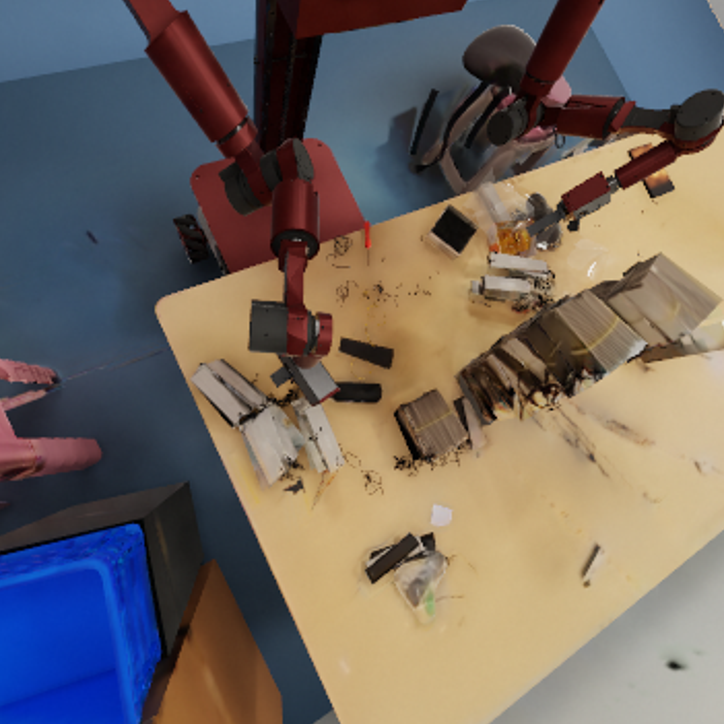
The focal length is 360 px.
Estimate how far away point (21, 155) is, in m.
1.444
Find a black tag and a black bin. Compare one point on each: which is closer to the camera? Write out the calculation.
Black tag: at (392, 562), depth ≈ 73.8 cm
Black bin: at (168, 566), depth ≈ 87.7 cm
Depths: 73.8 < 87.7
Answer: black tag
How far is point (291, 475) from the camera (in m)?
0.722
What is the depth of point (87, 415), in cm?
134.9
